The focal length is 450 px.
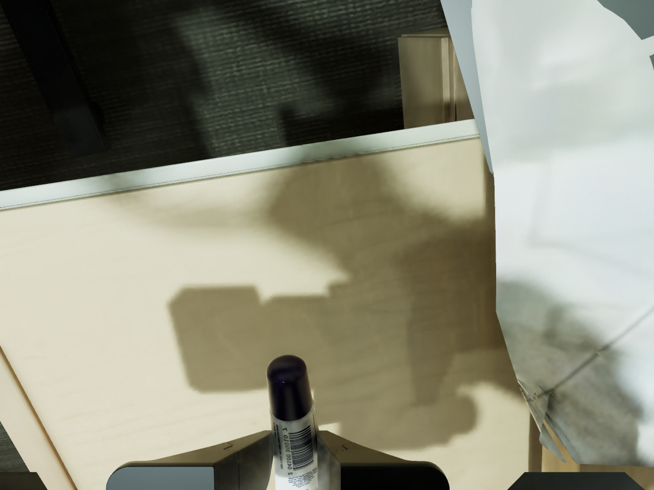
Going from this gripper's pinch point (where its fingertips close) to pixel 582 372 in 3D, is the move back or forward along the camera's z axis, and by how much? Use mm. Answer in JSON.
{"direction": "back", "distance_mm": 45}

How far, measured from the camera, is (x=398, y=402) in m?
0.261

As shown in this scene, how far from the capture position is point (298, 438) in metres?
0.178

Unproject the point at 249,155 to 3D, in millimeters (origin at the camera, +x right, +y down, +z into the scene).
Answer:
(-34, -40, 201)

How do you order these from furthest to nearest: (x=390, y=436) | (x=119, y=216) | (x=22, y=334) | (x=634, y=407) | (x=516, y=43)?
(x=390, y=436) > (x=22, y=334) > (x=119, y=216) > (x=634, y=407) > (x=516, y=43)

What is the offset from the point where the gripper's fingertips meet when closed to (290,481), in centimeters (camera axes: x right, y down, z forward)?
(-0.4, 2.0, 0.3)

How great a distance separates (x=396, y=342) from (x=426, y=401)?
0.155 feet

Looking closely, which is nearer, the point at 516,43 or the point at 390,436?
the point at 516,43

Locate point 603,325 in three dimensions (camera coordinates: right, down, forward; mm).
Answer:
(84, 24, 136)

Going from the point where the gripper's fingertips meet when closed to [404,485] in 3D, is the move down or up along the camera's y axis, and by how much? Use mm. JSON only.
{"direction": "up", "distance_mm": 18}

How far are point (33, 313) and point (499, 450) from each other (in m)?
0.277

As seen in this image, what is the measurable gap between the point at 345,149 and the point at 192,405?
165 millimetres

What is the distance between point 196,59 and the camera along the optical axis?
80.8 cm

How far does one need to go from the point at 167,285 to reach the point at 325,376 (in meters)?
0.098

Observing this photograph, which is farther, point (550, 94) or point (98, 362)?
point (98, 362)

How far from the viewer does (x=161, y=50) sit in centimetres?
79.9

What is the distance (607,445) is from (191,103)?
839mm

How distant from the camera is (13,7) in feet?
2.291

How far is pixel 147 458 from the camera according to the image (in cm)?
26.8

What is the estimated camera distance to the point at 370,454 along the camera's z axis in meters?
0.133

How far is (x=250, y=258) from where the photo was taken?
218 millimetres

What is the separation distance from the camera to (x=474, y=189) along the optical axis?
8.28 inches

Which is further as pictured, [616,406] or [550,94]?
[616,406]

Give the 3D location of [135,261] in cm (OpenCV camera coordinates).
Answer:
(-9.1, 0.8, 21.5)

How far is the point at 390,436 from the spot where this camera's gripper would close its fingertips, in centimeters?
10.1

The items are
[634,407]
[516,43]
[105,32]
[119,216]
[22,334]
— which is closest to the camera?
[516,43]

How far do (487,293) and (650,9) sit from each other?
154mm
